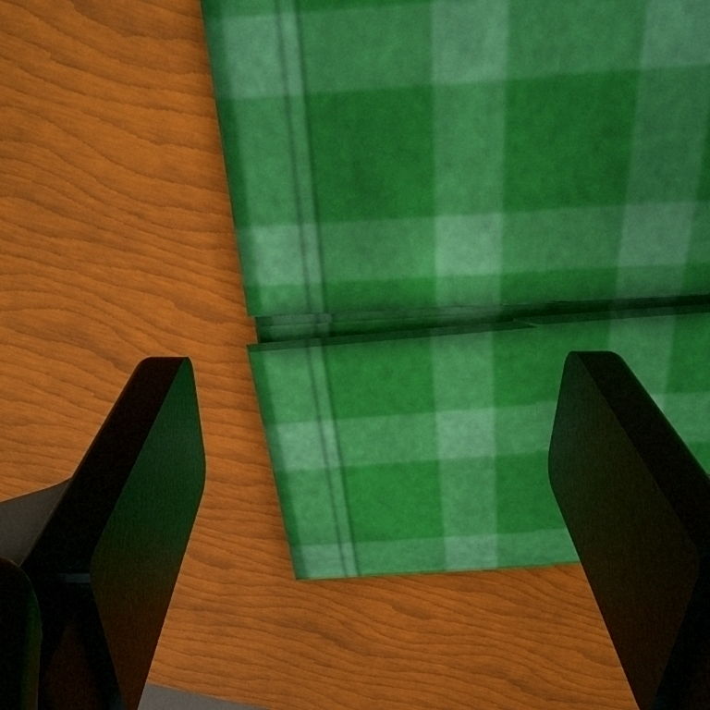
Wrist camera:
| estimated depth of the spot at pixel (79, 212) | 151 mm. |
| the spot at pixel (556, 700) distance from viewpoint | 219 mm. |
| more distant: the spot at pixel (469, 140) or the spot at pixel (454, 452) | The spot at pixel (454, 452). |
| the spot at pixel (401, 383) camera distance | 157 mm. |
